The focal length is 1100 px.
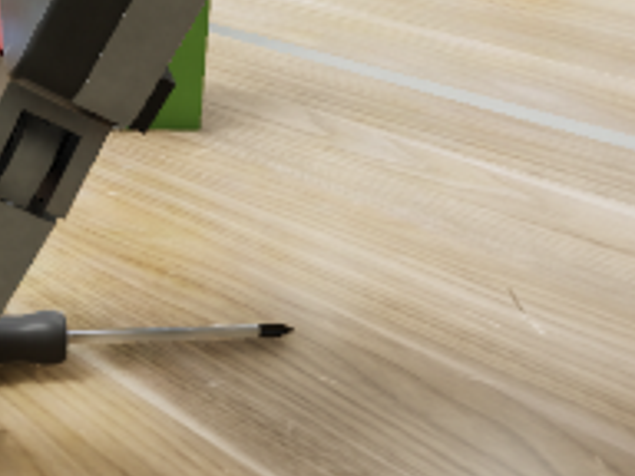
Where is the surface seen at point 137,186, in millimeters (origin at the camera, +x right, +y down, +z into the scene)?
(-101, -29, 612)

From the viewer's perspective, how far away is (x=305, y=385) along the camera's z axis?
0.457 m

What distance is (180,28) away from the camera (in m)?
0.330

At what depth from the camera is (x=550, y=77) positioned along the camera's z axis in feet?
2.553

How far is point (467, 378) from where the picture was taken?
0.469 metres

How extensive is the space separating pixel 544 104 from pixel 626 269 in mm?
205

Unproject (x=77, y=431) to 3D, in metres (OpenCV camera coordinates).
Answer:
(-0.093, 0.076, 0.419)

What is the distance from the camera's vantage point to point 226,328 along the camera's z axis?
47.3cm

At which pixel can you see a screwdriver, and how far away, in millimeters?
(11,338), 438 millimeters

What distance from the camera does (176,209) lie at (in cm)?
58.9

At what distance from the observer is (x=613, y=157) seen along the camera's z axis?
2.194 feet

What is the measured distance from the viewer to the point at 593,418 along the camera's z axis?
45.1 centimetres
